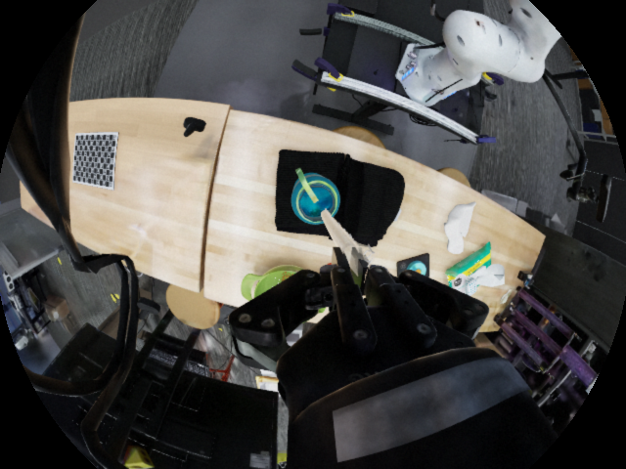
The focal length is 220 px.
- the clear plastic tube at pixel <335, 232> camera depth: 21 cm
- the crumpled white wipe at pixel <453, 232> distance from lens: 60 cm
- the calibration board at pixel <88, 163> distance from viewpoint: 47 cm
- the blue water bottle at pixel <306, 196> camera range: 46 cm
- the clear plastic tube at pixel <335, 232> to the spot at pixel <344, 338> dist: 14 cm
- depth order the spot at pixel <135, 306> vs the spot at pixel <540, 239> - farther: the spot at pixel <540, 239>
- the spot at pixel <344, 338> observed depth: 7 cm
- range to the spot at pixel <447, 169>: 89 cm
